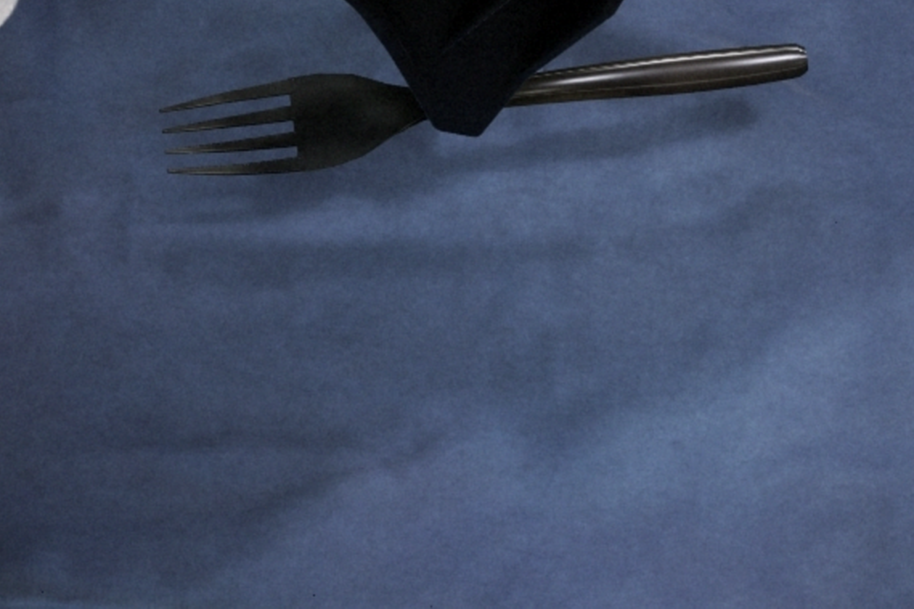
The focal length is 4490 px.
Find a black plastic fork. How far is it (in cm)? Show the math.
Location: (315, 111)
Opposite edges: (286, 78), (302, 171)
Span in the image = sqrt((302 - 286)^2 + (171 - 78)^2) = 94 px
True span: about 2.3 cm
Depth = focal length * true span / span in the image = 4490 * 2.3 / 94 = 109.9 cm
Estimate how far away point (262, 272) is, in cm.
110.1
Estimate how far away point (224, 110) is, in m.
1.13
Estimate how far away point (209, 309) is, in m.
1.09
